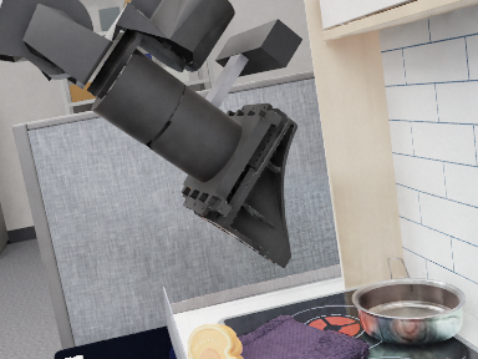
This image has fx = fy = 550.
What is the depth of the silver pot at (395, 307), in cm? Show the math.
Real size ≈ 9.6 cm
Opposite edges: (364, 285), (456, 334)
Size in pixels = √((456 − 364)² + (334 − 285)²) = 104 px
Depth = focal length × real size ÷ size in pixels = 550 × 9.6 ÷ 104 = 50.8 cm
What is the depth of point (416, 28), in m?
0.53
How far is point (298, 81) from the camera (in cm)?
72.2
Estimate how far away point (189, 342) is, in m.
0.48
